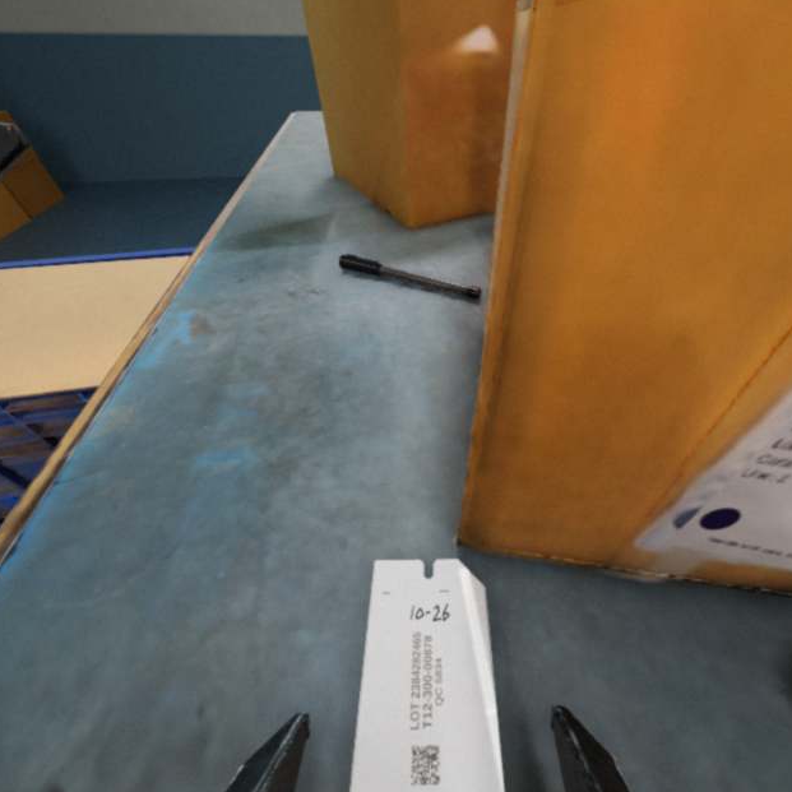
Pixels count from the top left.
[INFO] the thin dark rod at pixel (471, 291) fingertip range: 27.5 cm
[INFO] the spot at pixel (662, 508) from gripper fingertips: 9.2 cm
